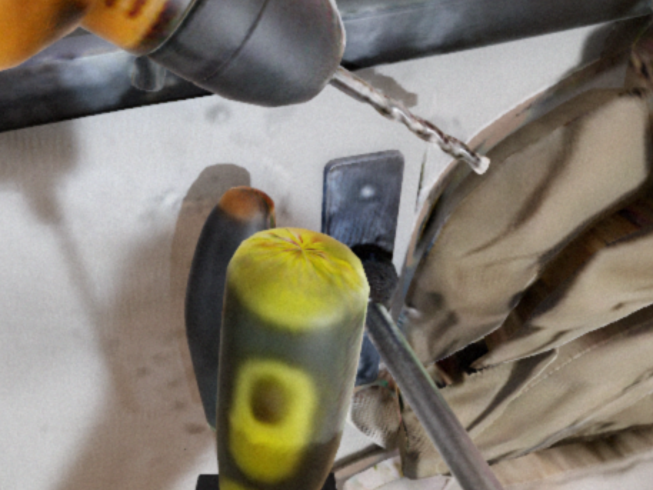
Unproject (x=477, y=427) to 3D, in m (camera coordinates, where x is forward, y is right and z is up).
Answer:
(0.344, 0.070, -0.085)

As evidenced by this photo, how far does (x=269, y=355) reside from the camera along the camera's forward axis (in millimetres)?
97

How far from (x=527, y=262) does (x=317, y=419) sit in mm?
203

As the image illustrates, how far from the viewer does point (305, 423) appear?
10.5 cm

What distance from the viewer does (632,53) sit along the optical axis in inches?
11.43

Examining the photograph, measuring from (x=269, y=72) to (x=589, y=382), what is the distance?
22.9cm

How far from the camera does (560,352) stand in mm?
335

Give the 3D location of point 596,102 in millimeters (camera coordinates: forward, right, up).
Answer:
(278, 98, 52)

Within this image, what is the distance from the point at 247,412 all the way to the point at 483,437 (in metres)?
0.270

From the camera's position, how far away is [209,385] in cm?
29.0

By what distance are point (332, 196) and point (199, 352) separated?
0.256ft

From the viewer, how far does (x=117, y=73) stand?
0.683 feet

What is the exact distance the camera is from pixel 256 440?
0.108m

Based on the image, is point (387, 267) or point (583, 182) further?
point (387, 267)

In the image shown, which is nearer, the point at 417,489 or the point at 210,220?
the point at 210,220

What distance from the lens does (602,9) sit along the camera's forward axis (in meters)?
0.253

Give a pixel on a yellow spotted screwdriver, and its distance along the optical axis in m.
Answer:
[295,310], 0.094 m

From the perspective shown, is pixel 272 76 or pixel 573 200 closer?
pixel 272 76
